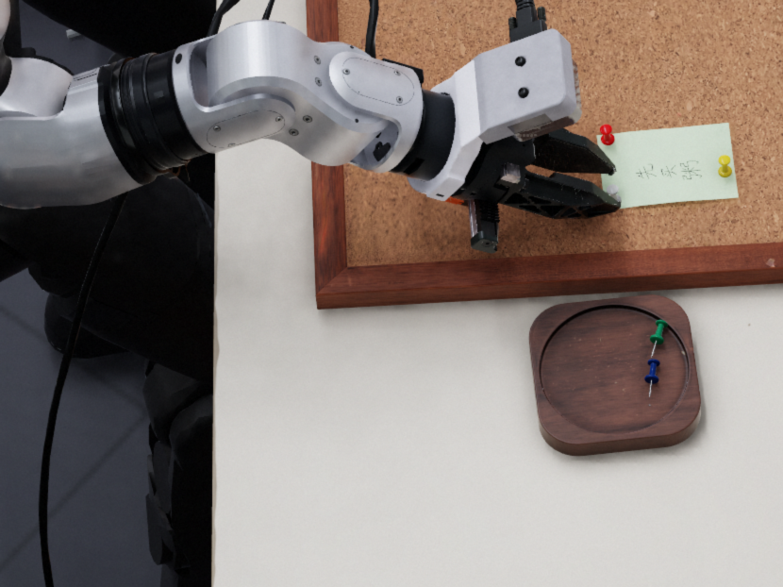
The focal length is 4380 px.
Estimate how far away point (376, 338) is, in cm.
245.6
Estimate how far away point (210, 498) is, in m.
2.939
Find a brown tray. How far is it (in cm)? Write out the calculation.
Position in the image: (574, 381)
Opposite edges: (533, 383), (696, 366)
Size in the image = √((696 - 533)² + (383 - 366)²) = 164 px
True size ≈ 9.1 cm
Depth = focal length × true size / size in the image = 4380 × 9.1 / 164 = 243.0 cm
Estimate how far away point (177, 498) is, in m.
2.933
